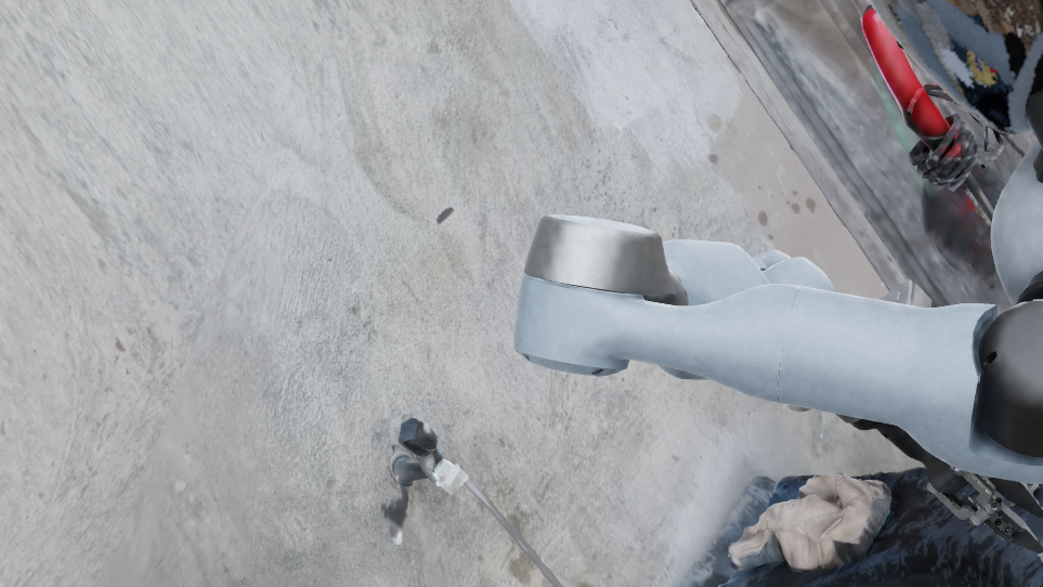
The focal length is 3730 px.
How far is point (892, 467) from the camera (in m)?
3.676
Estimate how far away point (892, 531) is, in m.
3.384
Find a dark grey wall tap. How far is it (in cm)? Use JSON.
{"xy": [432, 461], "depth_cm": 319.2}
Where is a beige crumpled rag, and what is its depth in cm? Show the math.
Pixel: (845, 527)
Edges: (771, 563), (885, 483)
Size in pixels = √((885 − 771)² + (563 − 483)²) = 139 px
Actual size ≈ 13.1 cm
Distance = focal length × actual size / size in pixels = 3730 × 13.1 / 139 = 351.5 cm
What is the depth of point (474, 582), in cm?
328.0
